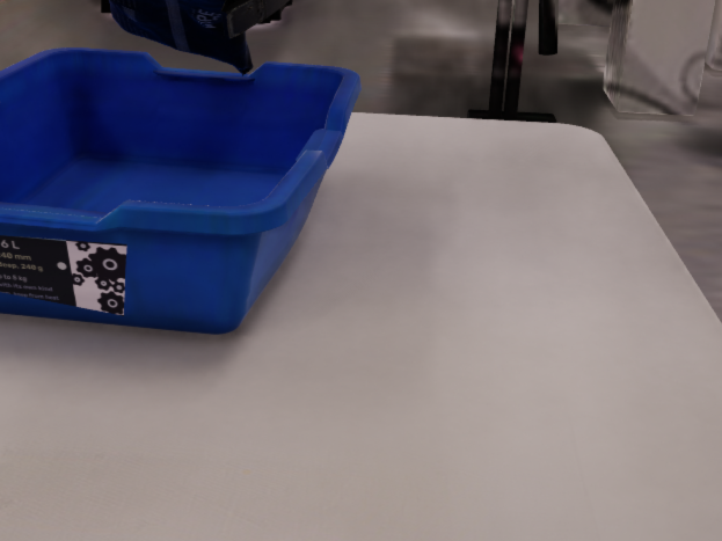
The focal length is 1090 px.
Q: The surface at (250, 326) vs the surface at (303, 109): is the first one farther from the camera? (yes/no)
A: No.
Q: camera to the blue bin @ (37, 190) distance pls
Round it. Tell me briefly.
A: That's 29 inches.
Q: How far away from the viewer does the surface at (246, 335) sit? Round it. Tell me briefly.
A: 22 inches from the camera.
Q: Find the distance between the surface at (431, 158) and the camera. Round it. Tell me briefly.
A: Roughly 34 inches.
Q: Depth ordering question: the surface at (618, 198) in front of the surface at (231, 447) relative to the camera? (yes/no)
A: No.
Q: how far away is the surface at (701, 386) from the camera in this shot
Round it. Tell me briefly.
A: Depth: 21 inches.
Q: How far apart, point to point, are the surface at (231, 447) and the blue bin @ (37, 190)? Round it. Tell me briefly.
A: Roughly 14 inches in a straight line.
